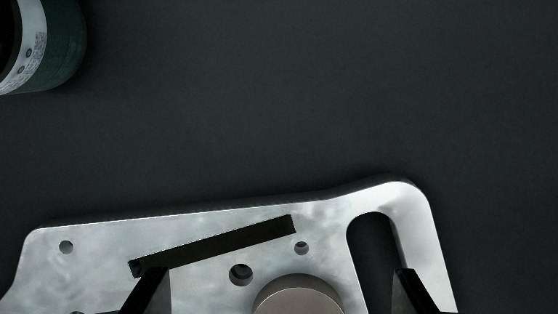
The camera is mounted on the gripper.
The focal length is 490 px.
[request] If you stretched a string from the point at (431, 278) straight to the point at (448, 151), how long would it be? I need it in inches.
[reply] Close to 3 in.
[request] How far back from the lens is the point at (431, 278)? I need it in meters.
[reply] It's 0.28 m away.
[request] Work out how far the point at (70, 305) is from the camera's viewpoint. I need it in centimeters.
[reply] I'd say 29 cm.
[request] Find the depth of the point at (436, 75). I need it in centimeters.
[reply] Close to 28 cm.
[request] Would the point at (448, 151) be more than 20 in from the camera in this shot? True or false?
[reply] false
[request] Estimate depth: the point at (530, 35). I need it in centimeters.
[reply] Around 27 cm.
